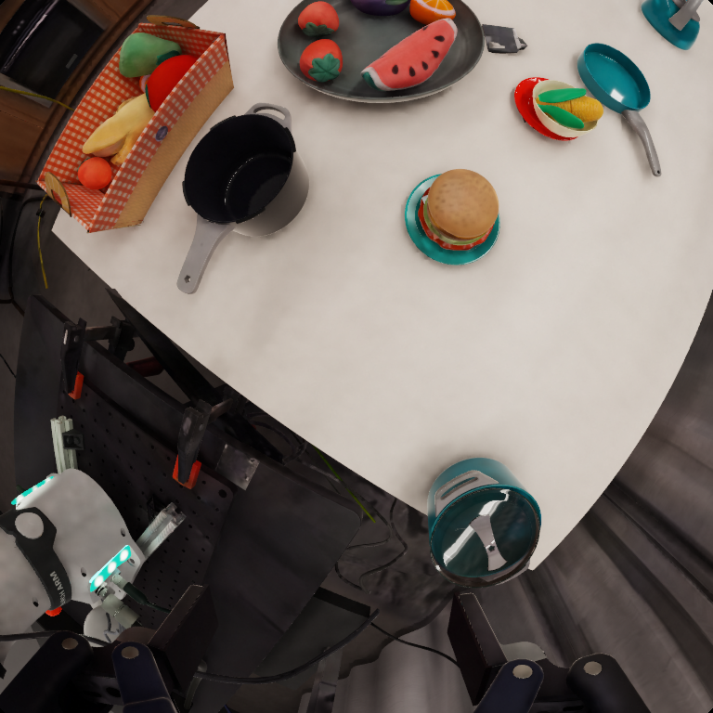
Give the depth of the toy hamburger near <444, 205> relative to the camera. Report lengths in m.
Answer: 0.271
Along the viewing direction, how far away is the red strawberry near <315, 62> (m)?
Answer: 0.279
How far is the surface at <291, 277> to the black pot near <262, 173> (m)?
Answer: 0.130
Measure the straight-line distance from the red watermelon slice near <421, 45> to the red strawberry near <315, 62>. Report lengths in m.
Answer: 0.116
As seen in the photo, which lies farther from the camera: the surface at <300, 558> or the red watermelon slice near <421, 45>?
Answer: surface at <300, 558>
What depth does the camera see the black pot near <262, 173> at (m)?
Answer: 0.345
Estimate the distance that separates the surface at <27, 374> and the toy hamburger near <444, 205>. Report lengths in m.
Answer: 0.648
